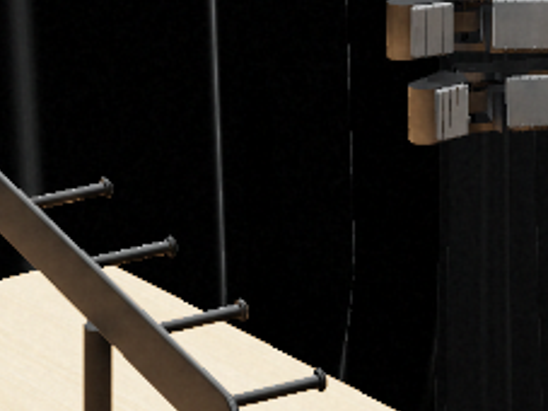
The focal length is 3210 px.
**Question:** In the actual world, the surface at 170,49 is how far from the surface at 358,68 in metres?
**Answer:** about 0.24 meters

**Question:** In the actual world, the surface at 112,136 is how far from the surface at 213,124 in metres?
**Answer:** about 0.09 meters

**Question:** In the actual world, the surface at 90,163 is how far from the surface at 136,223 in metres?
**Answer:** about 0.06 meters

**Question:** camera to the surface at 358,68 distance pls
Measure in metres.
**Answer:** about 2.82 meters

**Question:** Is the surface at 370,313 nearer than 1 meter to the camera or not?
**Answer:** no

